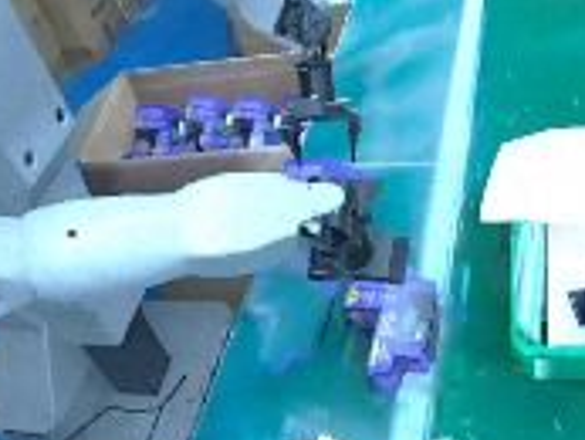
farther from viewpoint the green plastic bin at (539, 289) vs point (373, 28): point (373, 28)
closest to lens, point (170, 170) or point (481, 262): point (481, 262)
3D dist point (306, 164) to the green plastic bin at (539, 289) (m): 0.49
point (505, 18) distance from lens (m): 1.66
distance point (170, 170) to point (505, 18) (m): 0.88
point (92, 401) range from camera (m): 1.66
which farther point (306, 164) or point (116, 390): point (116, 390)
